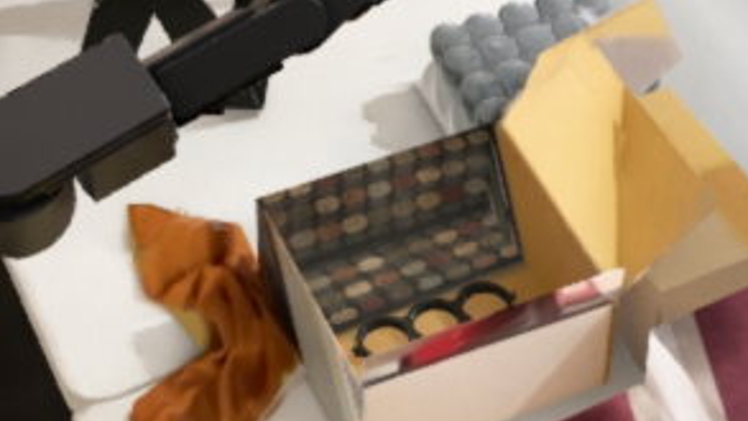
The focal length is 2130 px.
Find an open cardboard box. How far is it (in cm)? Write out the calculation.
Pixel: (514, 190)
Opposite edges: (301, 357), (685, 160)
Size in pixels = √((685 - 301)² + (357 - 160)²) = 432 px
Physical size ≈ 39.6 cm
Distance = focal length × physical size / size in pixels = 2130 × 39.6 / 432 = 195.2 cm
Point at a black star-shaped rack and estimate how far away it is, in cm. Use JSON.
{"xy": [126, 1], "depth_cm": 216.9}
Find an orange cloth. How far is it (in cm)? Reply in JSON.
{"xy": [238, 299], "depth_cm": 201.5}
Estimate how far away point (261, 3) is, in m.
1.738
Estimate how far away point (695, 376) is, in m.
1.841
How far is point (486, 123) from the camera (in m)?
2.087
